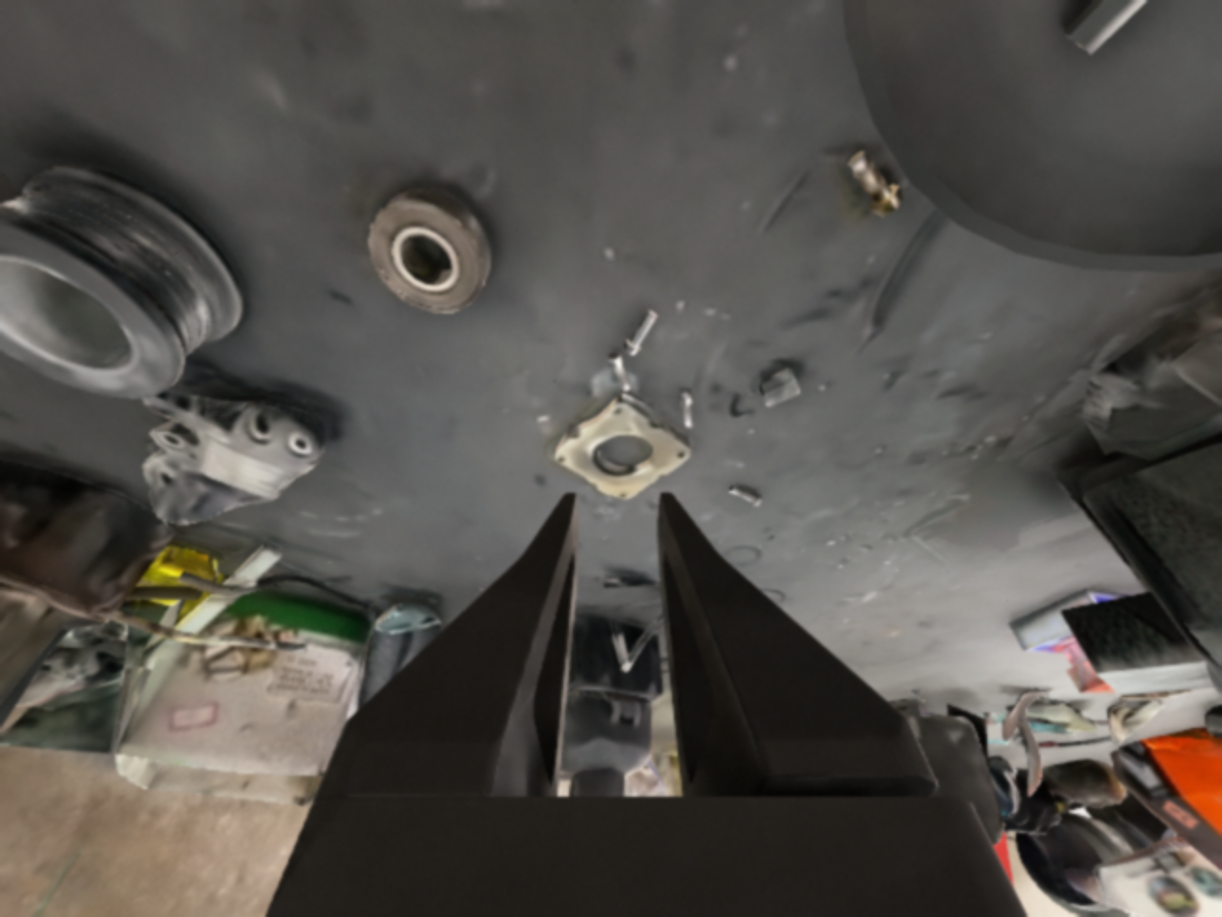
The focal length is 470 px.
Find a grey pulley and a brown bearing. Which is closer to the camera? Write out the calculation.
Grey pulley: at (104, 253), depth ≈ 12.6 cm
Brown bearing: at (451, 285), depth ≈ 14.9 cm
Compare the depths: 12.6 < 14.9
Answer: grey pulley
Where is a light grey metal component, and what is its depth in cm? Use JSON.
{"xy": [212, 447], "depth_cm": 19.3}
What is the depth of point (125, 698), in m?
0.299
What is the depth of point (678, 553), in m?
0.094
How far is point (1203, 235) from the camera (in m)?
0.079
